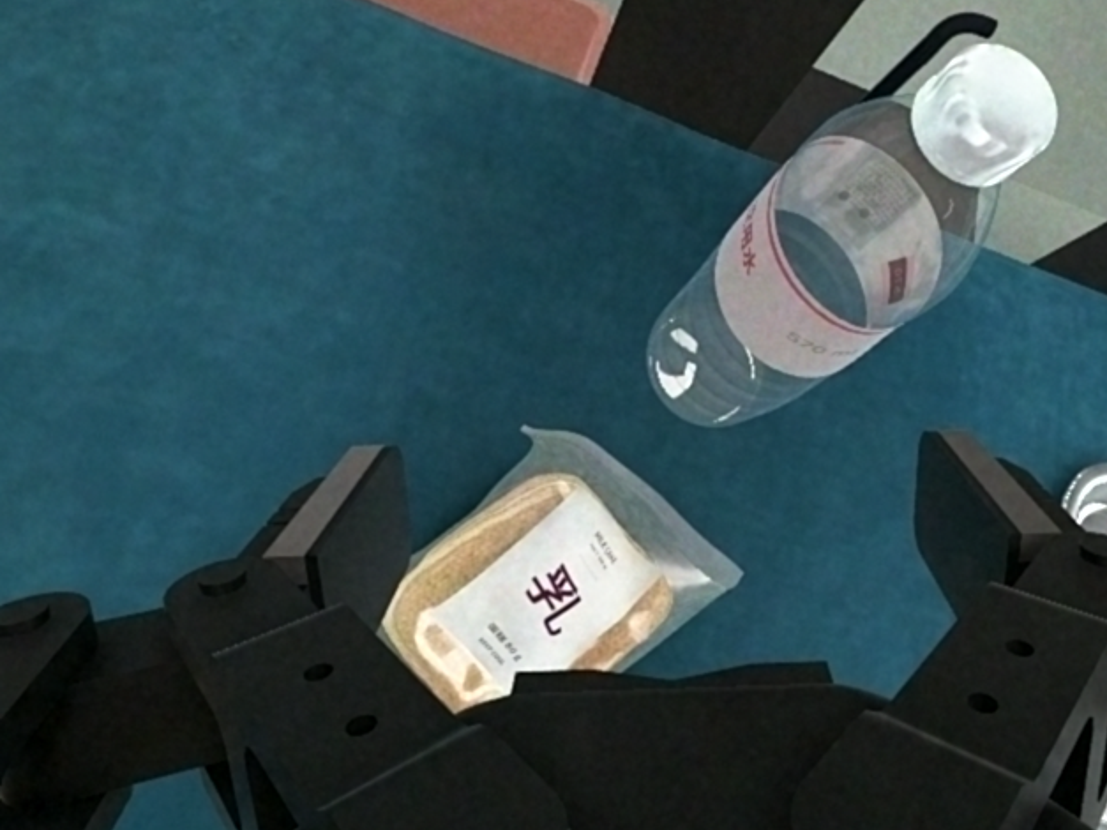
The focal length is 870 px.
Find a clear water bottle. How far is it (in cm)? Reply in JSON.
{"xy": [867, 258], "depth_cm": 24.6}
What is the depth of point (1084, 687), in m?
0.073
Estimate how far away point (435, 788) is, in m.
0.060
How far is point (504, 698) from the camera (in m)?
0.082
